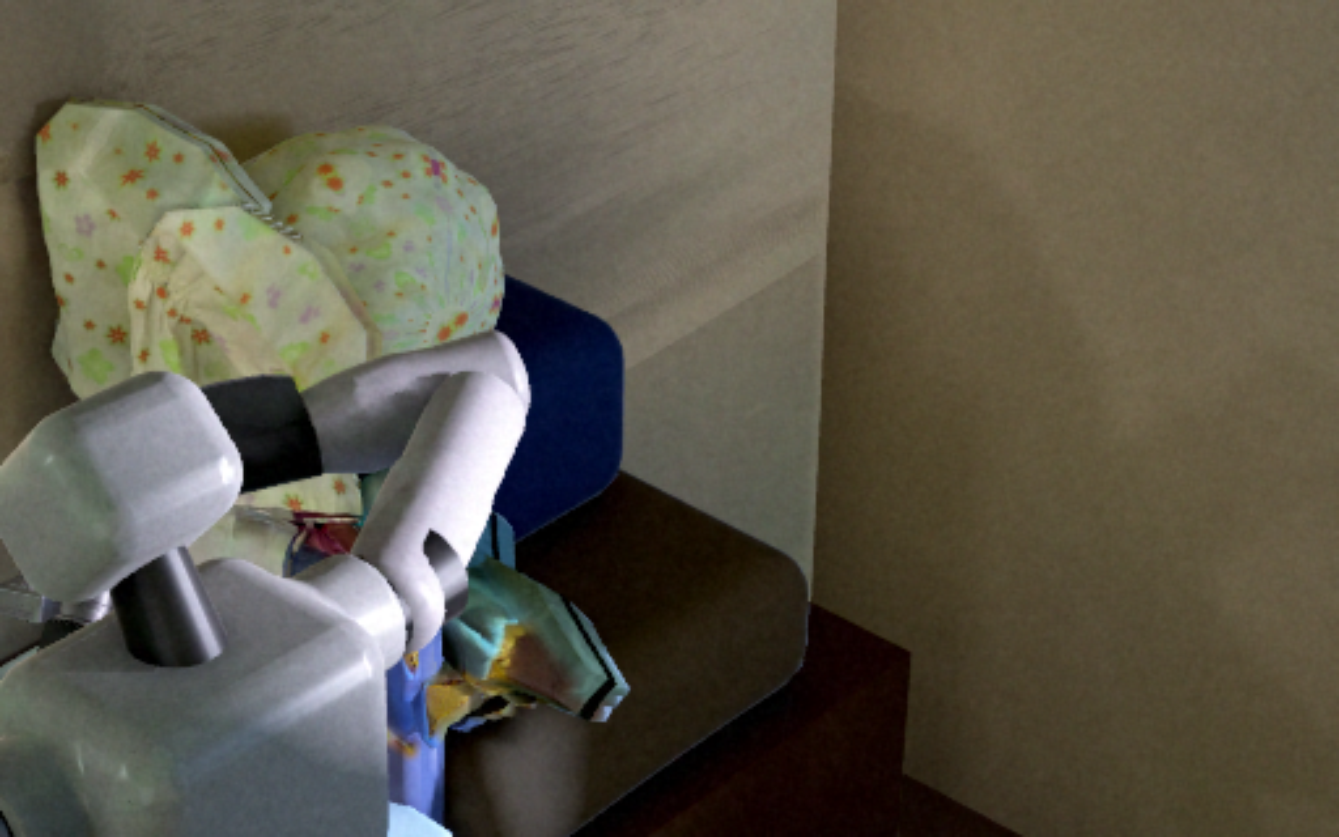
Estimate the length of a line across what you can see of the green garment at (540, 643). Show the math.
True size: about 11.4 cm
Endpoints: (510, 703), (564, 596)
Size in the image = sqrt((564 - 510)^2 + (703 - 596)^2) = 120 px
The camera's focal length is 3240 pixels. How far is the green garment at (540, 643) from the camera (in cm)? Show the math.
Distance from the camera = focal length * true size / size in the image = 3240 * 11.4 / 120 = 307.8 cm
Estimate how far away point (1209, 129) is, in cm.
358.2
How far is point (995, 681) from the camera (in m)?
4.151
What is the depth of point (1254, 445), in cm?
371.4
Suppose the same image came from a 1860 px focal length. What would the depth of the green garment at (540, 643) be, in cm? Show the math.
Distance from the camera = focal length * true size / size in the image = 1860 * 11.4 / 120 = 176.7 cm
